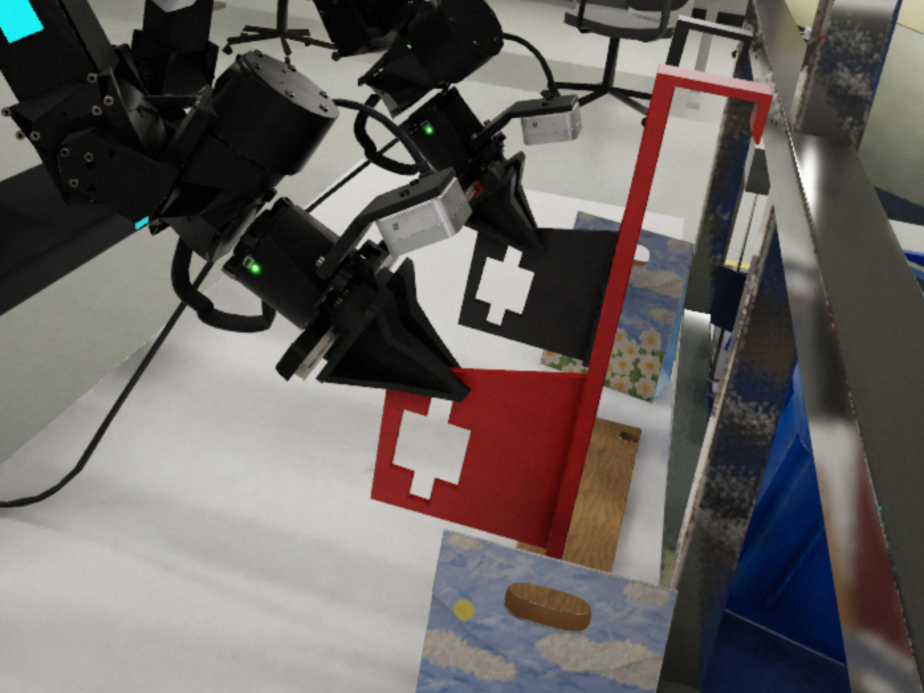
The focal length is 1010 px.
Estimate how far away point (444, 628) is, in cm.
51.8
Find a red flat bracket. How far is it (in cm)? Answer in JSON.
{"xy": [537, 461], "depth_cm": 58.6}
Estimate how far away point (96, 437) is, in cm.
69.4
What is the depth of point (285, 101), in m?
0.532
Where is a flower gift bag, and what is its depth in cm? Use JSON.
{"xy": [585, 684], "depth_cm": 50.5}
